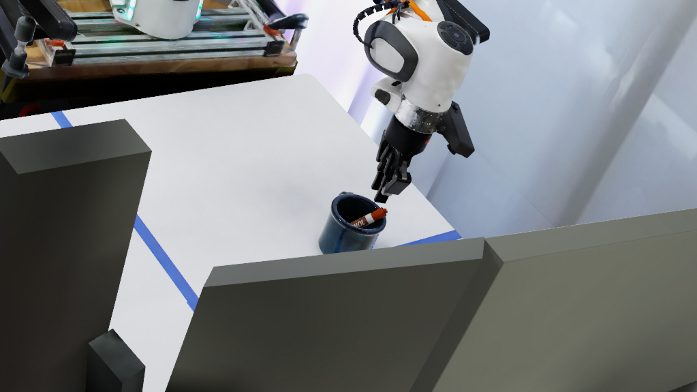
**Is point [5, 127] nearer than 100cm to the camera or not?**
No.

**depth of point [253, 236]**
I'd say 247cm.

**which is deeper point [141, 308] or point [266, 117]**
My answer is point [266, 117].

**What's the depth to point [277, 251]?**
The camera is 246cm from point [277, 251].

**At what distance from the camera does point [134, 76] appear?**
The depth is 272cm.

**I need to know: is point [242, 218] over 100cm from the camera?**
Yes.

